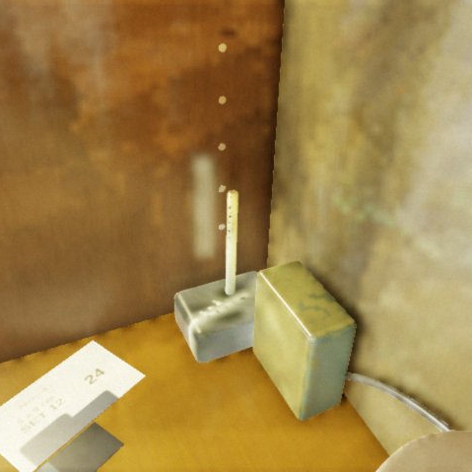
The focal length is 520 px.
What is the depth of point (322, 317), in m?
0.30
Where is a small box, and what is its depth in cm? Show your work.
Position in the image: (316, 368)
Edges: (261, 271), (341, 394)
Size in the image = sqrt((341 - 261)^2 + (394 - 271)^2) = 147 px
Actual size ≈ 9.4 cm
Depth = focal length * actual size / size in the image = 520 * 9.4 / 147 = 33.3 cm
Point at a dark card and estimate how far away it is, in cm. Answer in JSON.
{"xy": [77, 455], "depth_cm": 30.1}
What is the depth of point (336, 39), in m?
0.27
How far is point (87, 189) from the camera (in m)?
0.31
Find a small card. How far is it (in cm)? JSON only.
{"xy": [34, 440], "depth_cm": 30.7}
